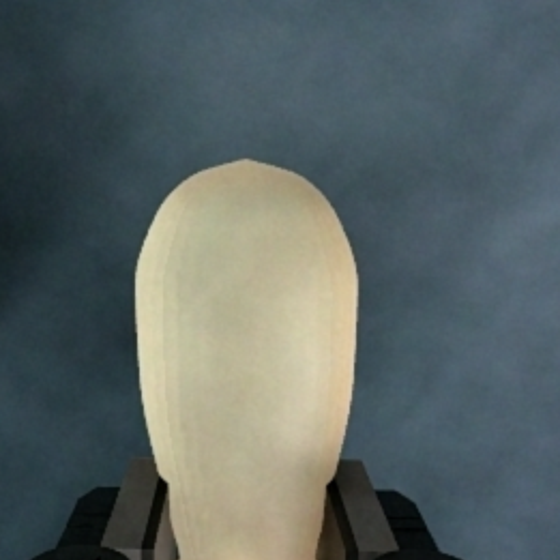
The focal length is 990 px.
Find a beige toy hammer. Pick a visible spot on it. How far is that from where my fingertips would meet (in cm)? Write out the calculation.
Where the fingertips would meet: pixel (245, 535), depth: about 15.0 cm
Beige toy hammer: pixel (249, 391), depth: about 13.0 cm
Forward = object depth - fingertip depth = 13.0 - 15.0 = -2.0 cm
Right of the fingertips: about 0.0 cm
Down from the fingertips: about -2.5 cm
Distance = sqrt(forward^2 + right^2 + down^2) = sqrt((-2.0)^2 + 0.0^2 + (-2.5)^2) = 3.2 cm
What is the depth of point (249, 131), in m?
0.174
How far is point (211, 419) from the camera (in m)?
0.131
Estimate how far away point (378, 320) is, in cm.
17.9
